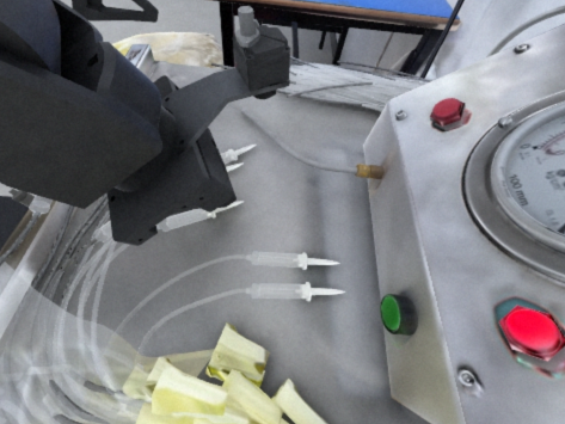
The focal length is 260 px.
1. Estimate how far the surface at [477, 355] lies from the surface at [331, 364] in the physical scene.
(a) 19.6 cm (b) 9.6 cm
b
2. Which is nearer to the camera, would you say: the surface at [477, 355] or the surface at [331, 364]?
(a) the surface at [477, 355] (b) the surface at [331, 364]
a
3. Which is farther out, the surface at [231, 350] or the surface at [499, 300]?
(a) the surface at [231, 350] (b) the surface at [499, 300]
a
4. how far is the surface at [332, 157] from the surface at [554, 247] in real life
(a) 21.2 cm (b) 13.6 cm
a
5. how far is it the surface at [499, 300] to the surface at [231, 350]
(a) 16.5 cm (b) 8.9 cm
a
